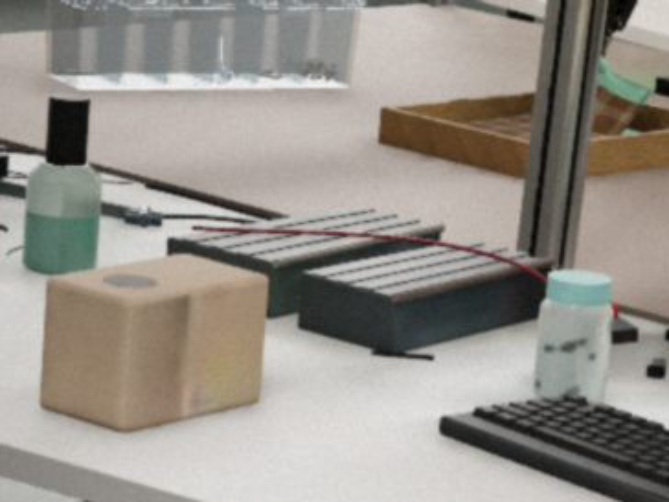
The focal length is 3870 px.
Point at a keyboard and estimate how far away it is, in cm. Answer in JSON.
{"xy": [660, 458], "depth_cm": 290.0}
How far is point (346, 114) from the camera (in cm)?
428.5
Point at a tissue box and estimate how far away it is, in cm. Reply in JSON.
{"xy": [192, 365], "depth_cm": 294.6}
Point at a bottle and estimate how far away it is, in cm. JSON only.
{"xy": [48, 190], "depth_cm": 338.3}
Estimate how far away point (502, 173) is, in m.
4.02
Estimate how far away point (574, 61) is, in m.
3.48
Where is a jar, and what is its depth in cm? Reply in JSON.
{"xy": [585, 315], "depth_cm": 309.8}
